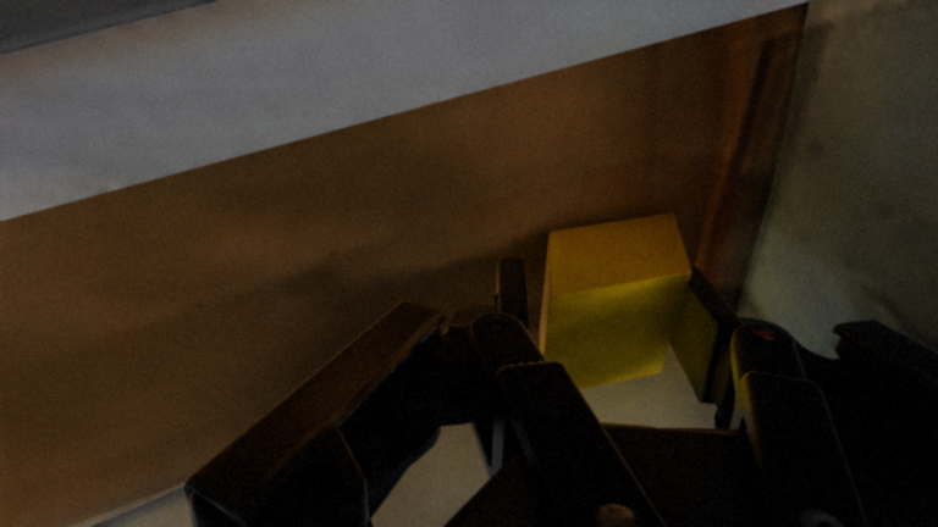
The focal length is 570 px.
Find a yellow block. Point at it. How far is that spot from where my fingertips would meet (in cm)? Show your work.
Where the fingertips would meet: pixel (593, 288), depth ≈ 17.0 cm
Yellow block: pixel (645, 259), depth ≈ 15.3 cm
Forward = object depth - fingertip depth = 15.3 - 17.0 = -1.7 cm
Right of the fingertips ≈ 1.0 cm
Down from the fingertips ≈ -0.8 cm
Distance = √(forward² + right² + down²) = √((-1.7)² + 1.0² + (-0.8)²) = 2.1 cm
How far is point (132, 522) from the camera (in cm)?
19.2
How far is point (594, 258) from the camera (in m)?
0.153
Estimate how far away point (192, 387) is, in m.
0.167
